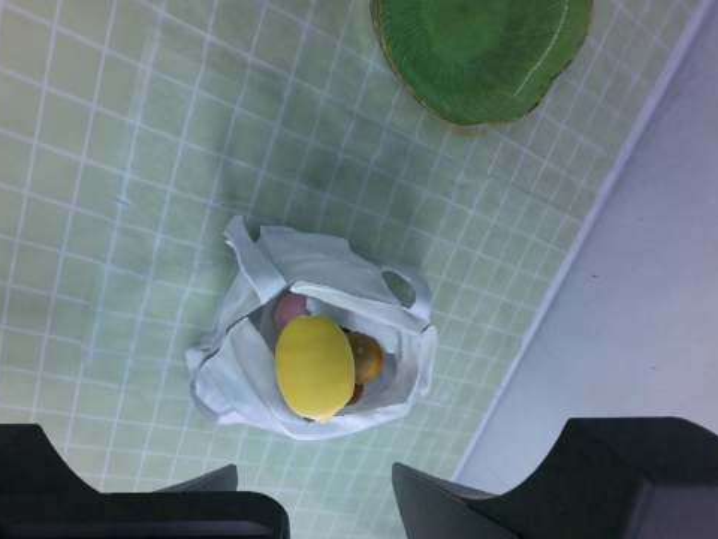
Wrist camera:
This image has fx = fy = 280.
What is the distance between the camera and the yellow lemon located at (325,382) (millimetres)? about 189 mm
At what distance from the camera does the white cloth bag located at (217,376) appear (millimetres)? about 224 mm
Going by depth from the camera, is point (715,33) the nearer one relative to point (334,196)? no
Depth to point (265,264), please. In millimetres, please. about 195 mm
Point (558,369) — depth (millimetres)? about 425 mm
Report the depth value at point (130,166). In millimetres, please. about 228 mm
